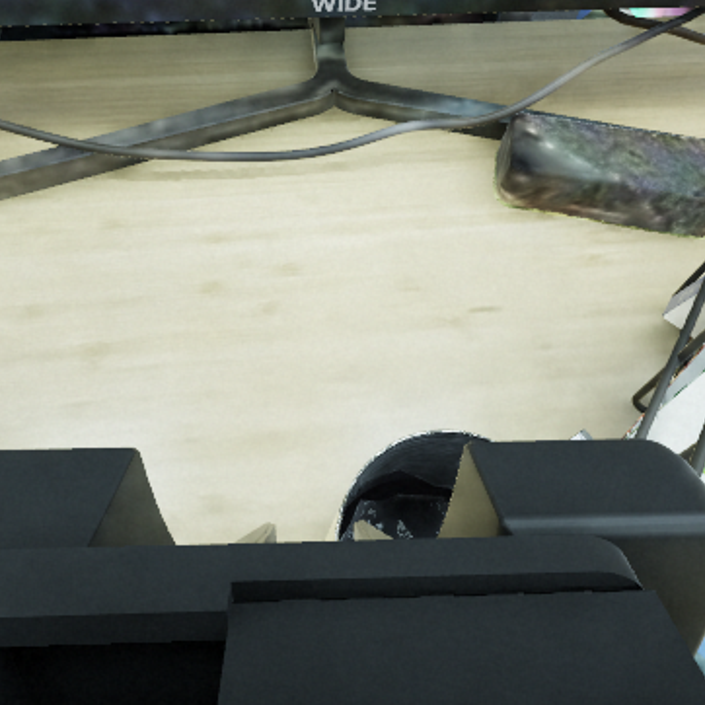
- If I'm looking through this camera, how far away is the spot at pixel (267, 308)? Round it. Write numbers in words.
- eleven inches
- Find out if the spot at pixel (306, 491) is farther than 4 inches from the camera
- yes
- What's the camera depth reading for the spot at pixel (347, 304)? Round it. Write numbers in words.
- eleven inches
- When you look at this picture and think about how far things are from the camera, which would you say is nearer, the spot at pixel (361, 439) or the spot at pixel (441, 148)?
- the spot at pixel (361, 439)
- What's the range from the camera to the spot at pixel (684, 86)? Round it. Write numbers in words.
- fifteen inches
